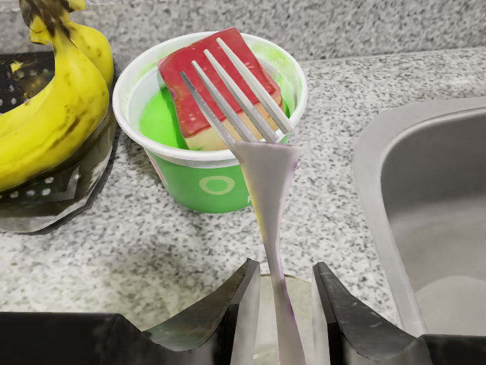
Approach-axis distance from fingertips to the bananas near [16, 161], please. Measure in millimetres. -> That'd be 150mm.
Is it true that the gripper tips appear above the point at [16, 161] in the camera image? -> No.
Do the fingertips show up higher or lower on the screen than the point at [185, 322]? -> In the image, the fingertips appear higher than the point at [185, 322].
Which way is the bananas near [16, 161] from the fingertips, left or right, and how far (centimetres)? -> Maybe 22.2cm left.
